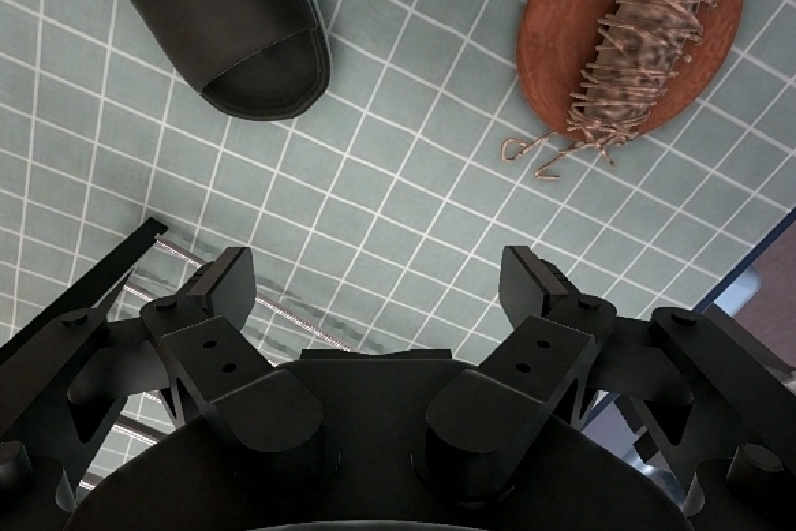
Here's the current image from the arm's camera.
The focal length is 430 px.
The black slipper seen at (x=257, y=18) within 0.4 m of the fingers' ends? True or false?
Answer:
True.
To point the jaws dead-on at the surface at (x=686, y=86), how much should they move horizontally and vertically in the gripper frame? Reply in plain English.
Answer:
Needs 0.230 m right and 0.055 m up to point at the surface at (x=686, y=86).
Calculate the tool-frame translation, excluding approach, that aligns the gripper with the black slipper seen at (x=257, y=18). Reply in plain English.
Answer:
To center the black slipper seen at (x=257, y=18) on the tool axis, the gripper moves 0.073 m left and 0.095 m up.
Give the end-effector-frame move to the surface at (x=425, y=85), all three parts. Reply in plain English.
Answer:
Approximately 0.037 m right, 0.056 m up and 0.208 m forward.
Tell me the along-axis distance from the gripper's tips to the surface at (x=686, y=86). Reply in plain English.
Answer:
The surface at (x=686, y=86) is 0.202 m ahead.
